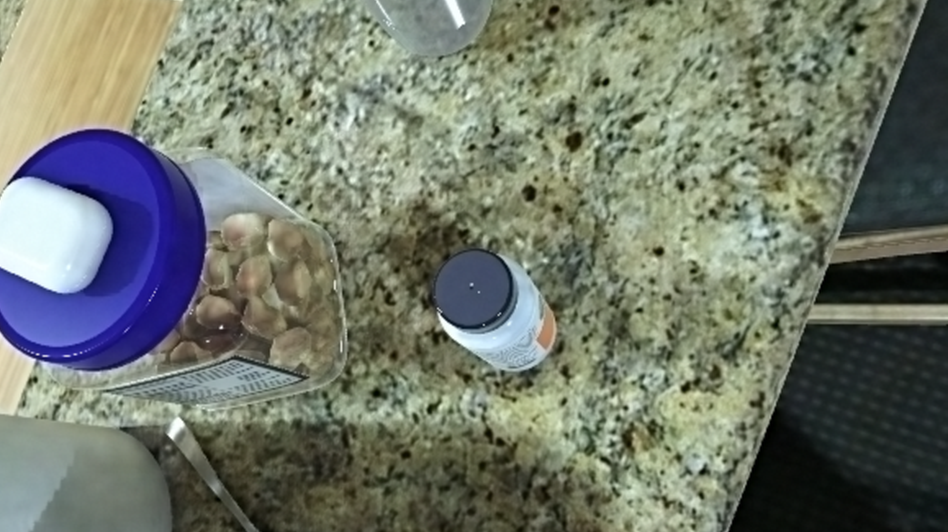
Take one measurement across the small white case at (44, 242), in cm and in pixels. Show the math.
Physical span ≈ 4.3 cm
Edge pixels: (29, 279), (67, 190)
Span in the image = sqrt((67 - 29)^2 + (279 - 190)^2) = 97 px
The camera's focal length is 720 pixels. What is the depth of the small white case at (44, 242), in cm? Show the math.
Depth = focal length * physical span / span in the image = 720 * 4.3 / 97 = 31.9 cm
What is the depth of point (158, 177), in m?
0.324
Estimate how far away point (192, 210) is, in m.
0.333
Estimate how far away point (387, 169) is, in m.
0.485
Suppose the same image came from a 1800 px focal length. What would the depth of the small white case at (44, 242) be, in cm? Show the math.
Depth = focal length * physical span / span in the image = 1800 * 4.3 / 97 = 79.8 cm
